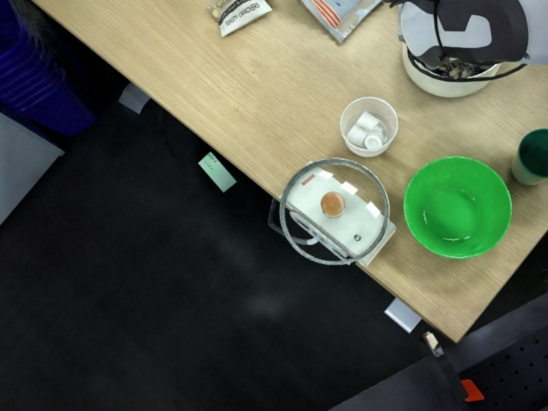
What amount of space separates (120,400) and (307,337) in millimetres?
560

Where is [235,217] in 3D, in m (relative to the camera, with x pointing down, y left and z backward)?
(0.037, 0.112, -1.784)

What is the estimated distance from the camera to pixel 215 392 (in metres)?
1.683

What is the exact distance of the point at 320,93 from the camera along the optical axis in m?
1.047

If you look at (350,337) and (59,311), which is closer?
(350,337)

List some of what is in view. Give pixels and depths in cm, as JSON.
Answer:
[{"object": "glass pot lid", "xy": [312, 214], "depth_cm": 91.7}, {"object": "green bowl", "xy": [444, 198], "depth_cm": 97.7}]

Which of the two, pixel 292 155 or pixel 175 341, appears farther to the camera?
pixel 175 341

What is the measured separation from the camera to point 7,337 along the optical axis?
5.890ft

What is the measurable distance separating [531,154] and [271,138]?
16.74 inches

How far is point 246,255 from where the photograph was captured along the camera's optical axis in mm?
1756

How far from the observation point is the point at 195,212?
5.915 feet

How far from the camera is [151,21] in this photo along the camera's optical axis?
112.0cm

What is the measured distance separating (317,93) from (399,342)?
2.852 ft

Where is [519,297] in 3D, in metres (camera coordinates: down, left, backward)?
(0.247, -0.663, -1.637)

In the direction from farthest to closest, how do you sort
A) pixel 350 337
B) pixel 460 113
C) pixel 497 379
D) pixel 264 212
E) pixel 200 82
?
pixel 264 212 → pixel 350 337 → pixel 200 82 → pixel 460 113 → pixel 497 379

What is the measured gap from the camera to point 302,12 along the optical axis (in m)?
1.085

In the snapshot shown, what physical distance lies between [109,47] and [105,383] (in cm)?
101.9

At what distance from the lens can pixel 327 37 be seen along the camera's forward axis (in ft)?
3.504
